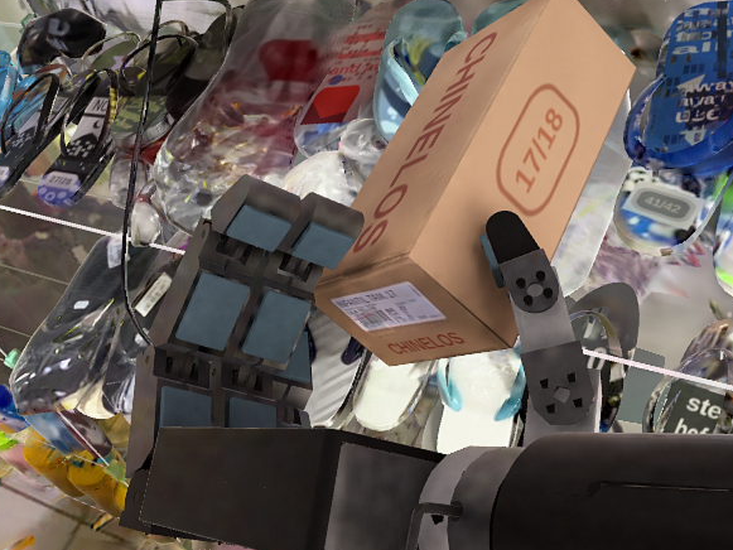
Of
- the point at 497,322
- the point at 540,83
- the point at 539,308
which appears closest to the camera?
the point at 539,308

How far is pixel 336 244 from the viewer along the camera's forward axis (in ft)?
1.153

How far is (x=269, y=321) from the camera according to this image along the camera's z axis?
0.361 metres

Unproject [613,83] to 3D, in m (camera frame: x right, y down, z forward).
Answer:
(0.127, -0.098, 0.431)

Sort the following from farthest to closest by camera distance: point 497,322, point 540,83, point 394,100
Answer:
point 394,100 > point 540,83 > point 497,322

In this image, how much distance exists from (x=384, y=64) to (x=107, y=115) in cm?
29.7

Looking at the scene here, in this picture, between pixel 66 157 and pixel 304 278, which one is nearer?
pixel 304 278

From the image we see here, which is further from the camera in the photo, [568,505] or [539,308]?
[539,308]

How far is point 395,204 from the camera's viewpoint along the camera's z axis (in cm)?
39.2

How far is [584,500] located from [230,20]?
65.7 centimetres

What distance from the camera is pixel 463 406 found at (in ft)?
2.895

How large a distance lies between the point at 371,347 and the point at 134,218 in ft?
1.217

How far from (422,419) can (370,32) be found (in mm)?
423

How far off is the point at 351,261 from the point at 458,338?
2.39 inches

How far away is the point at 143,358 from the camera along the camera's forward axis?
35.8 cm

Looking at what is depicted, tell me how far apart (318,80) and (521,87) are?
0.339m

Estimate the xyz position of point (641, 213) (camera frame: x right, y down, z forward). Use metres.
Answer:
(0.182, -0.041, 0.555)

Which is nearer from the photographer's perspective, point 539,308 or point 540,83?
point 539,308

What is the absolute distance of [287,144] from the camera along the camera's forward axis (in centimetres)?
68.2

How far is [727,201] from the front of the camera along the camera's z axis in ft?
1.861

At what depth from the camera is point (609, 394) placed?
2.750 feet

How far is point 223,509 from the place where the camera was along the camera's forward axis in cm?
24.9

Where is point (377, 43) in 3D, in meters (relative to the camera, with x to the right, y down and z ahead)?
(0.010, -0.197, 0.715)
